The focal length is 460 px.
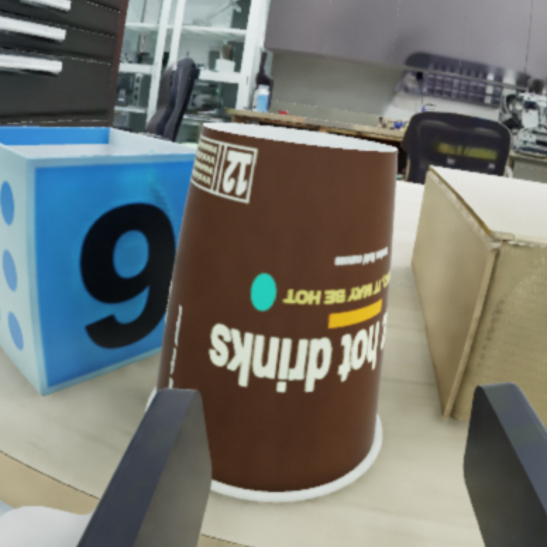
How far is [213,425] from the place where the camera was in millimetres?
134

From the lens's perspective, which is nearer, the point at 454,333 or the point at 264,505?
the point at 264,505

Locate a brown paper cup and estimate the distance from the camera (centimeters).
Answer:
[298,229], 11.5 centimeters

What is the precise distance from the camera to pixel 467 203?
202mm

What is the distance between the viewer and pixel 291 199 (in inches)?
4.45

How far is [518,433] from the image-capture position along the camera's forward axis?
0.053 metres

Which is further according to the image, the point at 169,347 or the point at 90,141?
the point at 90,141

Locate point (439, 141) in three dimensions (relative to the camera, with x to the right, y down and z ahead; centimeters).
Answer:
(68.1, -52.8, 175.6)

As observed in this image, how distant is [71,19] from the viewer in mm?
645

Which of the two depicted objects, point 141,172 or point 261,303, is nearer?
point 261,303

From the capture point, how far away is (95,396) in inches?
6.82

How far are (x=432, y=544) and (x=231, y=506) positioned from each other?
0.061 meters

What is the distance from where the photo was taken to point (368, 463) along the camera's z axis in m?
0.152

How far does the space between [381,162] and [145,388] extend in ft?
0.430

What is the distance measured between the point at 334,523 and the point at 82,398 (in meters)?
0.104

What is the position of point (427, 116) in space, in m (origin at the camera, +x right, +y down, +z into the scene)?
(0.633, -0.631, 1.736)

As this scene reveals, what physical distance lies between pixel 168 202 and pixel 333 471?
0.121 m

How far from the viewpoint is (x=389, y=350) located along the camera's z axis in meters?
0.239
